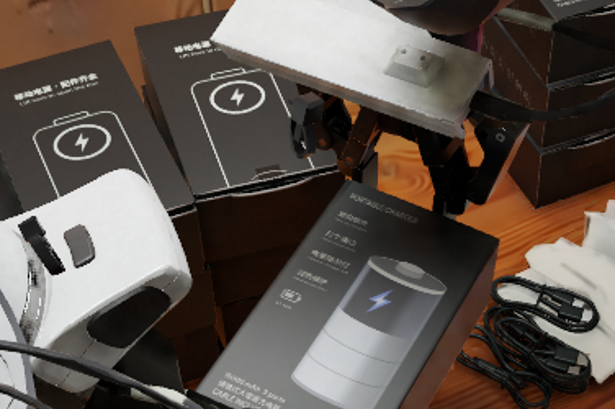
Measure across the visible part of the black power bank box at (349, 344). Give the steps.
Physical span ≈ 11.2 cm
Edge pixels: (264, 294), (434, 394)
Span in pixels = √((434 − 264)² + (394 − 294)²) = 197 px
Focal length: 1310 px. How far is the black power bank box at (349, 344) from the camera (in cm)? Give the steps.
Distance = focal length × physical span ÷ span in pixels = 1310 × 11.2 ÷ 197 = 74.5 cm
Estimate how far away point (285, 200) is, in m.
0.830
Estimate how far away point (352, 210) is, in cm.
76.6
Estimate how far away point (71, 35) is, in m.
1.430
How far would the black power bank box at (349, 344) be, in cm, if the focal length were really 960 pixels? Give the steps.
Distance = focal length × physical span ÷ span in pixels = 960 × 11.2 ÷ 197 = 54.6 cm
